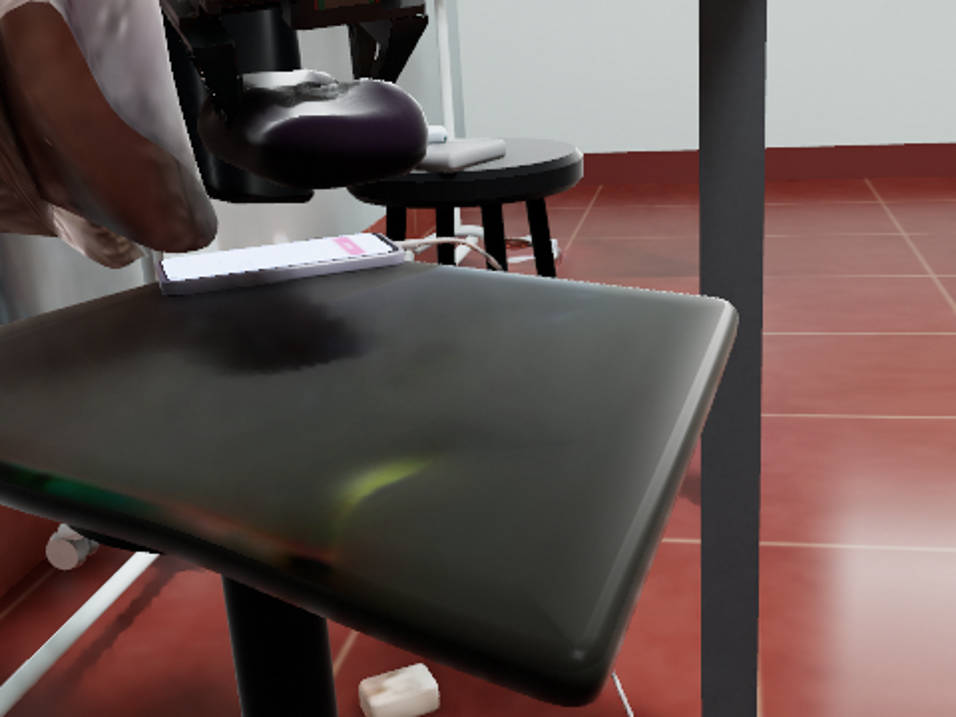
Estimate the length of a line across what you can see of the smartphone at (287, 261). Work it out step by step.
Actual span ≈ 16.1 cm
Edge pixels: (157, 279), (397, 246)
Apparent span = √((397 - 157)² + (279 - 246)²) = 242 px
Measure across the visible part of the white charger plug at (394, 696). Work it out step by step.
Actual span ≈ 6.8 cm
Edge pixels: (362, 706), (435, 684)
Apparent span = √((435 - 362)² + (706 - 684)²) = 76 px
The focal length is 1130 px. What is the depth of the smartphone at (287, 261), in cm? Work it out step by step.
Distance = focal length × actual span / apparent span = 1130 × 16.1 / 242 = 75.2 cm
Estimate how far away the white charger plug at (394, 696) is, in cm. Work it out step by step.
Distance = focal length × actual span / apparent span = 1130 × 6.8 / 76 = 101.1 cm
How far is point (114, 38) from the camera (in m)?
0.697
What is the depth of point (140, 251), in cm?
104.3
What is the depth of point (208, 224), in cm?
83.4
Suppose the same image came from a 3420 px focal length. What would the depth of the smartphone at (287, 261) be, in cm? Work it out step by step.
Distance = focal length × actual span / apparent span = 3420 × 16.1 / 242 = 227.5 cm
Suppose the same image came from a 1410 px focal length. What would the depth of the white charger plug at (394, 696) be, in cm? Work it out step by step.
Distance = focal length × actual span / apparent span = 1410 × 6.8 / 76 = 126.2 cm
